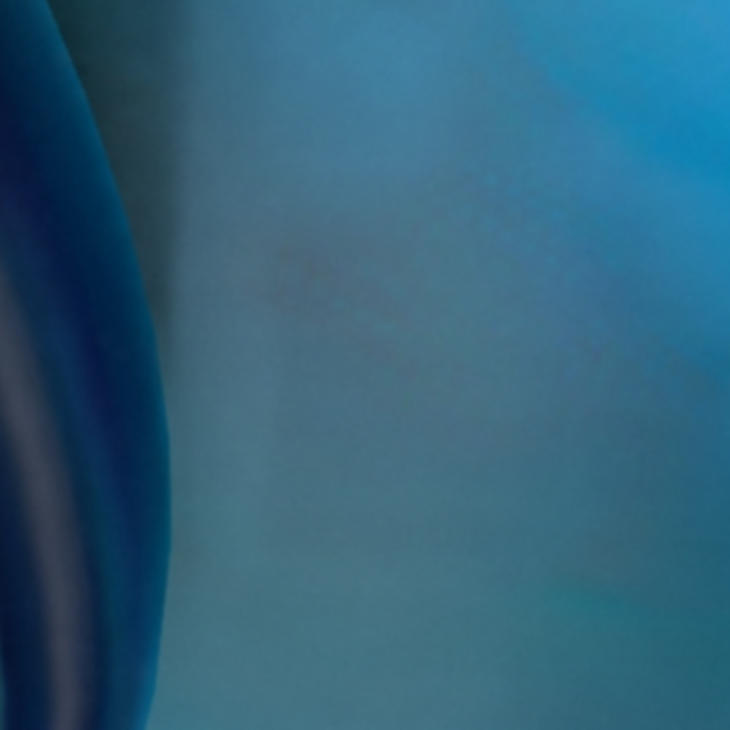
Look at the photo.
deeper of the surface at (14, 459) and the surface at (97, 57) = the surface at (97, 57)
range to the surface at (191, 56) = 5.4 inches
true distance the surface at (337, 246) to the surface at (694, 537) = 2.0 inches
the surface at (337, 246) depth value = 5.7 inches
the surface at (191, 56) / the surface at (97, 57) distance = 0.4 inches
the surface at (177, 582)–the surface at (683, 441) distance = 2.2 inches
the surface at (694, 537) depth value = 6.2 inches
